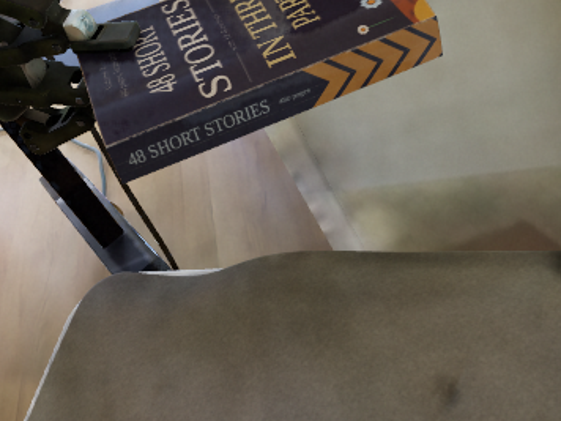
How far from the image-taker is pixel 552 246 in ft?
2.617

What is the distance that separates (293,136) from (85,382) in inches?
10.12

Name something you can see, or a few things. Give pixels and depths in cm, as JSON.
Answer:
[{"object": "dark purple paperback", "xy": [301, 29], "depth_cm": 42.1}]

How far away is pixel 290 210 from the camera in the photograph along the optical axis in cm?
132.7

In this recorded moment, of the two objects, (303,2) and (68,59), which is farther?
(68,59)

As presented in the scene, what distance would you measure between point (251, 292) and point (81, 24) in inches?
8.12

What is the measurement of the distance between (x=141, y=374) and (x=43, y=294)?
1003 mm

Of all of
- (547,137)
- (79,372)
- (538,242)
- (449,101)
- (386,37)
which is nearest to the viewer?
(386,37)

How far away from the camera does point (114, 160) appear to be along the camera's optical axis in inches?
15.82

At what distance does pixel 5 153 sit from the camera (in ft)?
6.271

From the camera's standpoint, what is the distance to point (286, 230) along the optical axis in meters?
1.297

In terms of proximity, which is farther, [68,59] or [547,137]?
[68,59]

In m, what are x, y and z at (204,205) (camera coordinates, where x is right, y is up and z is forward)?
(-0.142, 0.009, 1.435)

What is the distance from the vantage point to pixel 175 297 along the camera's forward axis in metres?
0.568

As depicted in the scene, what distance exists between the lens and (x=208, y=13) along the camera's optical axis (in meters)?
0.449

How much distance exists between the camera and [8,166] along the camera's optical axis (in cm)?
185.9

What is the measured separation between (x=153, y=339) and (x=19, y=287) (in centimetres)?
105.1

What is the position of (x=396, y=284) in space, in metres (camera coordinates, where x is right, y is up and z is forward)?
(0.071, -0.046, 0.484)
